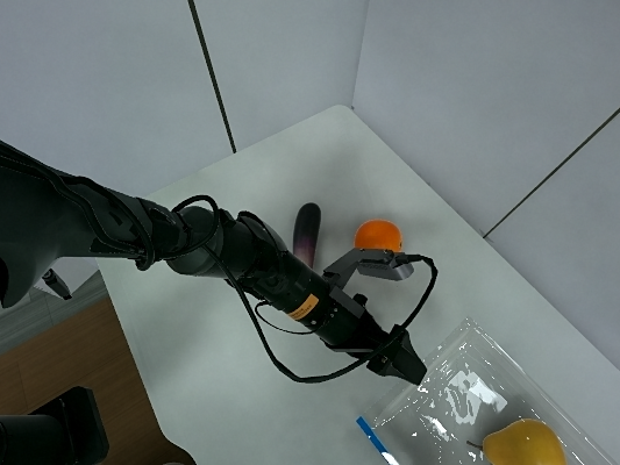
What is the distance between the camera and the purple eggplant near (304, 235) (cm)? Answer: 54.3 cm
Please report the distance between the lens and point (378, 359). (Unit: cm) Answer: 33.6 cm
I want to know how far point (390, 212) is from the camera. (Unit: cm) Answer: 61.6 cm
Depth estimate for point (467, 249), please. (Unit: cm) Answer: 58.1 cm
